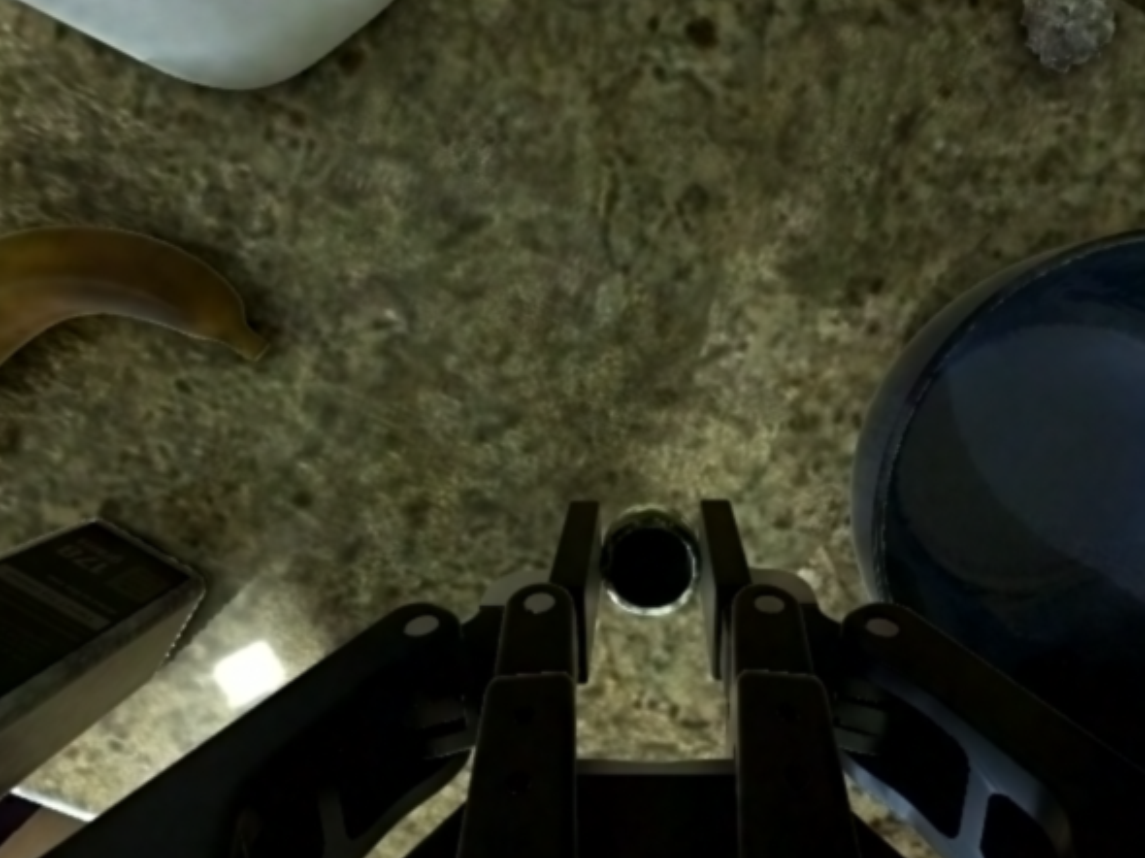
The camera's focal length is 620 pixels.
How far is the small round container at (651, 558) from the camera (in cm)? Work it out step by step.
Physical size: about 2.6 cm
Edge pixels: (651, 503), (651, 615)
Apparent size = 615 - 503 = 112 px
Depth = focal length * physical size / apparent size = 620 * 2.6 / 112 = 14.4 cm
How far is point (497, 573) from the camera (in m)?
0.258
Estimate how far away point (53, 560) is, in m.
0.218
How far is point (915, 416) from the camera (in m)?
0.247
